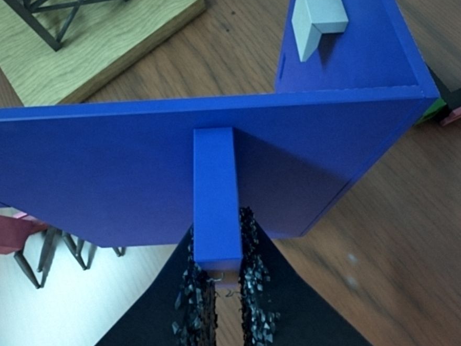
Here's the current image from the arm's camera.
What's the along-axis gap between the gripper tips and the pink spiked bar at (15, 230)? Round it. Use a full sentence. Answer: Looking down the gripper's axis, the fingertips are behind the pink spiked bar at (15, 230) by 9 centimeters.
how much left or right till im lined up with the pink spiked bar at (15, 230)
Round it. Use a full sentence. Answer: The arm's lateral step to align the jaws with the pink spiked bar at (15, 230) is 15 centimeters left.
